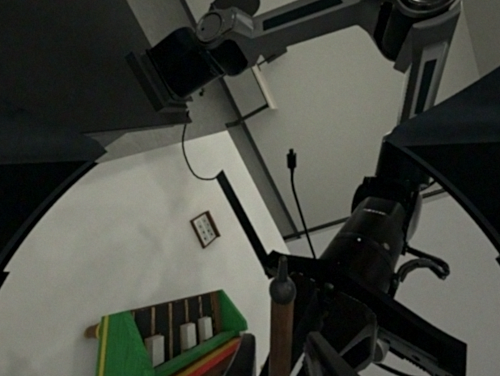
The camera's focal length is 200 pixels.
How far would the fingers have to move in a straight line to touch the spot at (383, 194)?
212mm.
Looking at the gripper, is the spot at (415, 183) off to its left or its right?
Right.
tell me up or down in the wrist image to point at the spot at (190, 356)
Down.
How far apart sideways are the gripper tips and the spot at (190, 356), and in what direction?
Left: 86mm.
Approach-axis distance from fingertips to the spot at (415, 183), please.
127mm.
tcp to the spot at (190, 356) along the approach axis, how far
139mm.
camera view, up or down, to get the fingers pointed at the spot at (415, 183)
Up.
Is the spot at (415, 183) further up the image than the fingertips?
Yes.
